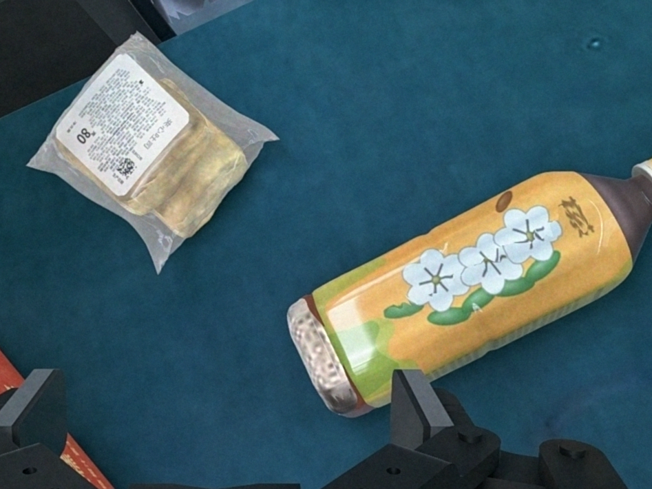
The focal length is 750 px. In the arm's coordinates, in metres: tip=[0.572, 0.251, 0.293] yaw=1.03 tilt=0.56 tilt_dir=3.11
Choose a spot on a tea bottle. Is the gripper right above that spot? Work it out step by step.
Tea bottle: pixel (496, 259)
Where the gripper would land: (360, 428)
Error right in the picture ≈ 0.075 m
Error up in the picture ≈ 0.069 m
Picture right, in the arm's axes = (cos(yaw), sin(yaw)) = (cos(1.03), sin(1.03)) = (0.515, 0.857)
Picture up, in the arm's axes = (-sin(yaw), cos(yaw)) = (-0.857, 0.515)
Move = error right * picture right + error up * picture up = 0.075 * (0.515, 0.857) + 0.069 * (-0.857, 0.515) = (-0.021, 0.100) m
Target = tip + move = (0.572, 0.251) + (-0.021, 0.100) = (0.551, 0.351) m
Length of the move = sqrt((-0.021)^2 + 0.100^2) = 0.102 m
Lined up (within 0.02 m)? 0.102 >= 0.02, so no
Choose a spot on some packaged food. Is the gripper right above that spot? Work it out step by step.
Packaged food: pixel (138, 163)
Where the gripper would land: (360, 428)
Error right in the picture ≈ -0.111 m
Error up in the picture ≈ 0.144 m
Picture right, in the arm's axes = (cos(yaw), sin(yaw)) = (cos(1.03), sin(1.03)) = (0.515, 0.857)
Picture up, in the arm's axes = (-sin(yaw), cos(yaw)) = (-0.857, 0.515)
Move = error right * picture right + error up * picture up = -0.111 * (0.515, 0.857) + 0.144 * (-0.857, 0.515) = (-0.181, -0.021) m
Target = tip + move = (0.572, 0.251) + (-0.181, -0.021) = (0.391, 0.230) m
Length of the move = sqrt((-0.181)^2 + (-0.021)^2) = 0.182 m
Lined up (within 0.02 m)? 0.182 >= 0.02, so no
